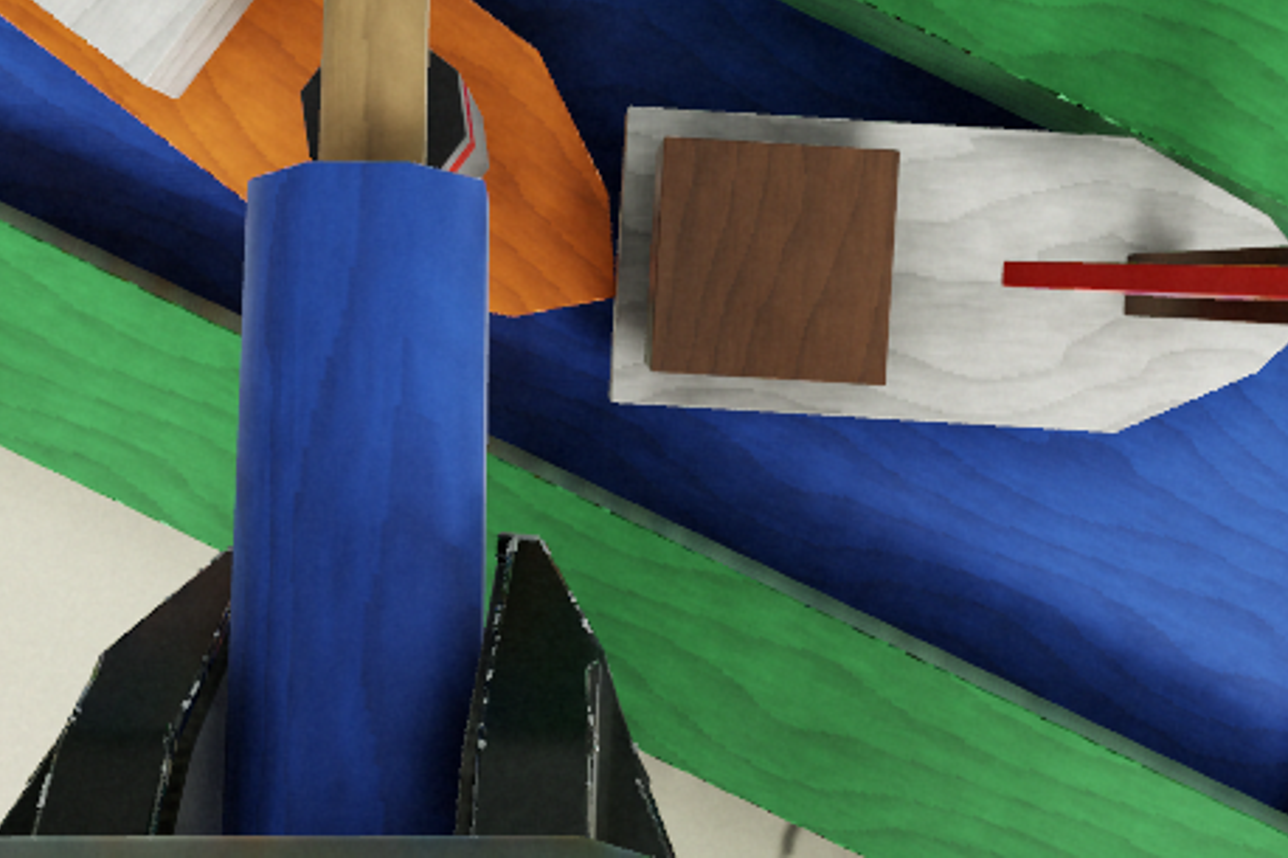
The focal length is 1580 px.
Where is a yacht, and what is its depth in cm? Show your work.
Pixel: (881, 263)
Edge pixels: (1038, 427), (1056, 132)
Span in the image = √((1056 - 1038)² + (427 - 132)²) = 296 px
True span ≈ 3.8 cm
Distance from the camera = focal length × true span / span in the image = 1580 × 3.8 / 296 = 20.3 cm
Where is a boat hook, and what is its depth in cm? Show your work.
Pixel: (383, 611)
Edge pixels: (245, 280), (488, 290)
Span in the image = √((488 - 245)² + (290 - 280)²) = 243 px
True span ≈ 1.8 cm
Distance from the camera = focal length × true span / span in the image = 1580 × 1.8 / 243 = 11.7 cm
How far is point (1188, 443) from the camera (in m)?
0.221
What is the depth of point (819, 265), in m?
0.187
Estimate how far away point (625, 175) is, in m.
0.203
